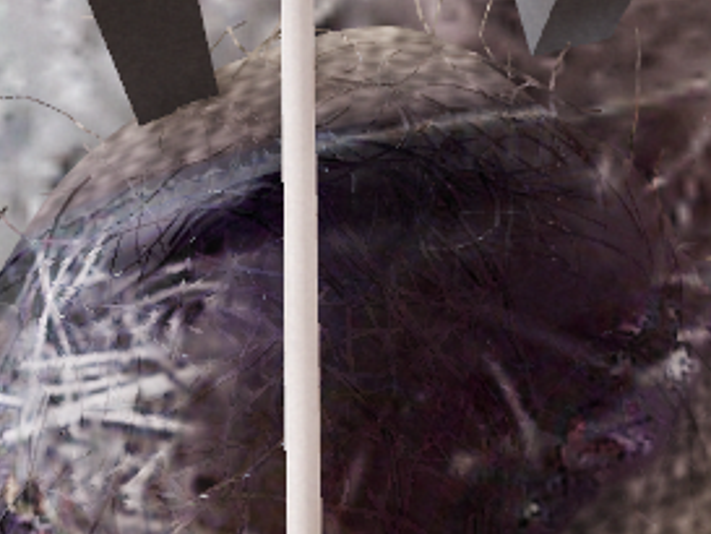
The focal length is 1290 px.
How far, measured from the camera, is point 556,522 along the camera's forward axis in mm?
485

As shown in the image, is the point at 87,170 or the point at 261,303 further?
the point at 87,170

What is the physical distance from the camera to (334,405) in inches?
19.28

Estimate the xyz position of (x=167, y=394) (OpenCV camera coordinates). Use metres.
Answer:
(-0.073, 0.050, 0.500)

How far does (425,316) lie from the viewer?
1.636 ft

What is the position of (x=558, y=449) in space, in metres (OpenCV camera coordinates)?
(0.077, 0.069, 0.490)

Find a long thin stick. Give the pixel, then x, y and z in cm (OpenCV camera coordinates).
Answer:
(295, 214), at (-0.7, -0.6, 14.0)

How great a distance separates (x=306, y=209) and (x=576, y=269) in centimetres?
40.9

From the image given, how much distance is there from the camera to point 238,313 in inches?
19.38

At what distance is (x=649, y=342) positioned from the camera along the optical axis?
1.852ft

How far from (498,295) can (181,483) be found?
0.463ft

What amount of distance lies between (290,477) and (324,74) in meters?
0.52

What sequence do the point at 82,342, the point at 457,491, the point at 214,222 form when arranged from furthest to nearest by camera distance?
the point at 82,342 → the point at 214,222 → the point at 457,491

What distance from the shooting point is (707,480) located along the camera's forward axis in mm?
585

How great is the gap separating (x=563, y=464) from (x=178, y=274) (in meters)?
0.17

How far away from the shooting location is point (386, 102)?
1.948ft

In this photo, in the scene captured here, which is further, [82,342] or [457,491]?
[82,342]

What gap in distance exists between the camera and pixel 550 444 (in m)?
0.49
